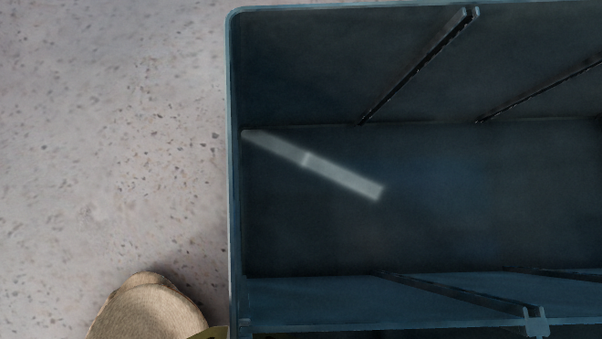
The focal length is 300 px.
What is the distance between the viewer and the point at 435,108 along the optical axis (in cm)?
15.4

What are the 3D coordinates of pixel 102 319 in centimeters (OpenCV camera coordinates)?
(-10.2, 7.7, 13.0)

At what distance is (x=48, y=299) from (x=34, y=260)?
0.081ft

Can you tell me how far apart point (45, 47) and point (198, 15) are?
0.106m

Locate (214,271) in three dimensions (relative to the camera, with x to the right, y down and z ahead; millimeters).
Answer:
(-51, 58, 160)

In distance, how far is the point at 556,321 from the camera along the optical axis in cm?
7.4

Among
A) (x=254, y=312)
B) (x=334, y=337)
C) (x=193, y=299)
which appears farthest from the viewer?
(x=193, y=299)

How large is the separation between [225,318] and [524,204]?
6.27 inches

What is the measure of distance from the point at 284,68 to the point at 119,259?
141 mm

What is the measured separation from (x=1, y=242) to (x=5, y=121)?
0.258ft

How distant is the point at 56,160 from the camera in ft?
0.517

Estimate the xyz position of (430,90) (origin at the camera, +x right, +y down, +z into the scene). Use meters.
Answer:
(0.048, -0.031, 0.136)

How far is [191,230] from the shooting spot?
162 mm

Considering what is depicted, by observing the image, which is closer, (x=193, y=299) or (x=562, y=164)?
(x=193, y=299)

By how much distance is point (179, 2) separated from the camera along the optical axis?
0.187 m

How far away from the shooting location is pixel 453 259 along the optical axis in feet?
0.508

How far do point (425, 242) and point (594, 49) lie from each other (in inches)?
3.45

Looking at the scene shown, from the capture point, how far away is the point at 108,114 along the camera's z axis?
167 mm

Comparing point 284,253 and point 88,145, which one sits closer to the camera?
point 284,253

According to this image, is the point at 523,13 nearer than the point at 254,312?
No

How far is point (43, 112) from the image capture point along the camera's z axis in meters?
0.162

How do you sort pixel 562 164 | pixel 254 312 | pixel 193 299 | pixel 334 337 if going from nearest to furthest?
1. pixel 254 312
2. pixel 334 337
3. pixel 193 299
4. pixel 562 164

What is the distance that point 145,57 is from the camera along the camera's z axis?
177mm
